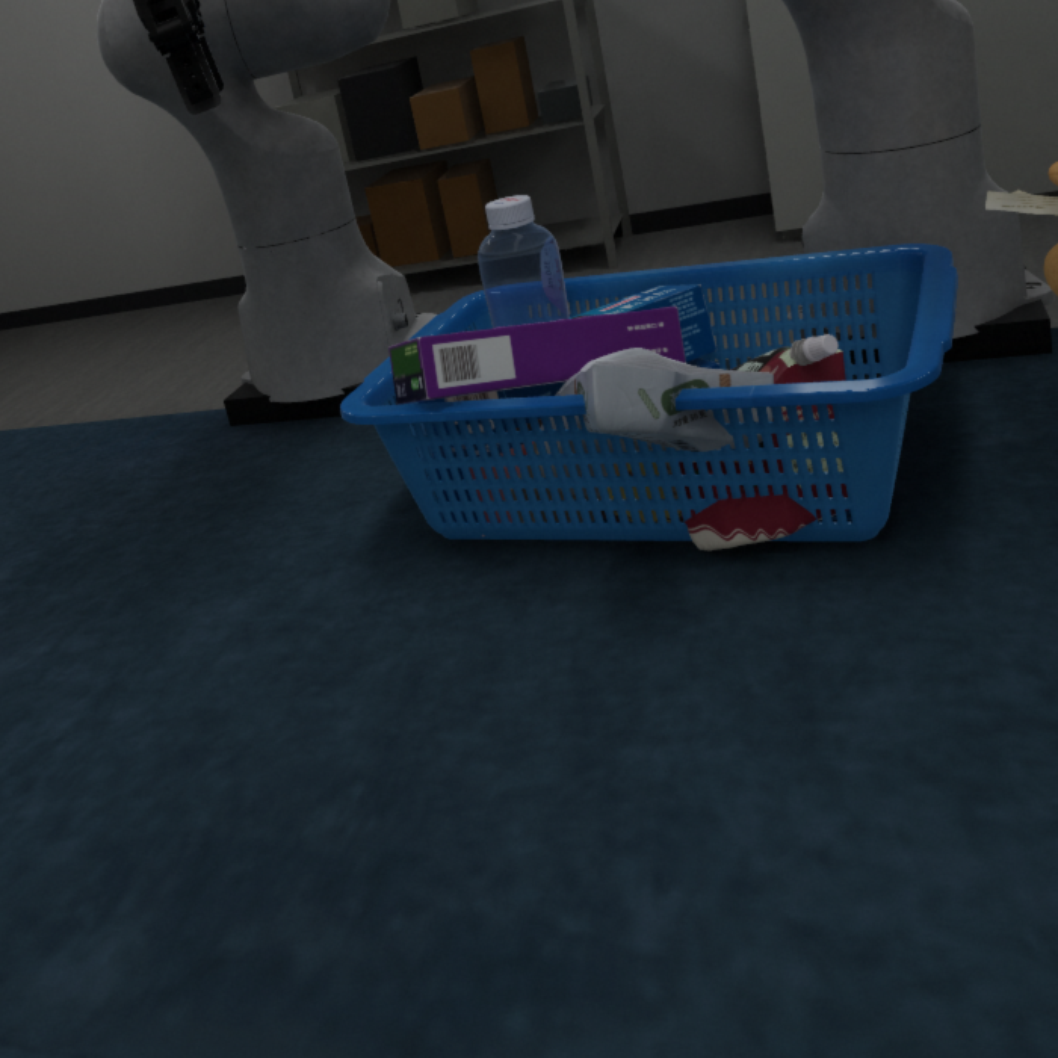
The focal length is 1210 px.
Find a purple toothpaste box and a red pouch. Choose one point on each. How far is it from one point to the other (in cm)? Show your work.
Purple toothpaste box: at (559, 348), depth ≈ 73.5 cm
Red pouch: at (750, 526), depth ≈ 67.3 cm
Difference across the image ≈ 13.9 cm
Depth difference = 73.5 − 67.3 = 6.2 cm
Straight-line distance = √(difference across the image² + depth difference²) = √(13.9² + 6.2²) = 15.2 cm
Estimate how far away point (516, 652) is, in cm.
64.3
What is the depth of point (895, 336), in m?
0.815
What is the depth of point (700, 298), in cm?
83.3
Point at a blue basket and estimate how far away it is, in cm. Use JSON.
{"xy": [910, 275], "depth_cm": 80.2}
